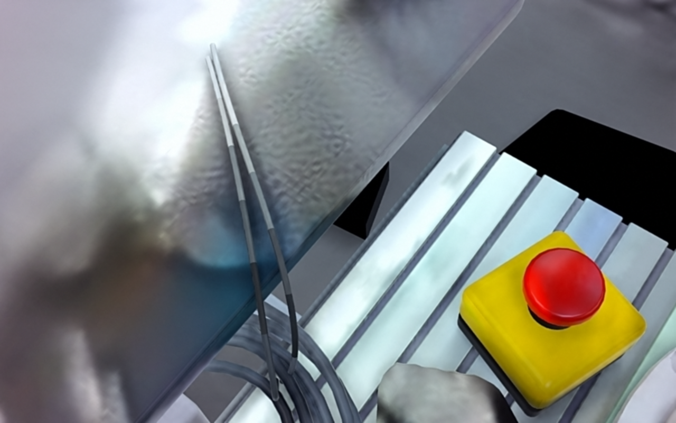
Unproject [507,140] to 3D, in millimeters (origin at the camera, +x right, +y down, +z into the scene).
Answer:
(313, -131, 1424)

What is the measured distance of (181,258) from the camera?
41.5cm

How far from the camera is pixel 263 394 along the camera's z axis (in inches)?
17.42

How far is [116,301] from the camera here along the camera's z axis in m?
0.405

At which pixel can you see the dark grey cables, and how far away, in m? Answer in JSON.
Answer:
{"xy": [265, 337], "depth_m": 0.394}

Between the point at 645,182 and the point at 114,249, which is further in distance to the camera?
the point at 645,182

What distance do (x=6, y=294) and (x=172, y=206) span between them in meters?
0.098

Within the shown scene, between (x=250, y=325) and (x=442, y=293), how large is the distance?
0.117 meters

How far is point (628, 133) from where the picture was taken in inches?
55.79

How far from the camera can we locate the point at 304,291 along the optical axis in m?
1.297

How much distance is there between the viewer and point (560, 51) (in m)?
1.522

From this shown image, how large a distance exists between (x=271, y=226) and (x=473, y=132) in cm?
107.5

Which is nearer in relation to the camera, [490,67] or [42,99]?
[42,99]

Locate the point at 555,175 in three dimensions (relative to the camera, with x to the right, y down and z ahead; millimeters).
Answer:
(385, -63, 1370)

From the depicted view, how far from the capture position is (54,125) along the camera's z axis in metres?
0.465

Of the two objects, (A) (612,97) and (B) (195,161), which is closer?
(B) (195,161)

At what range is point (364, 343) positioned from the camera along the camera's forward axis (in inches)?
17.89

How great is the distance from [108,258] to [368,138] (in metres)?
0.160
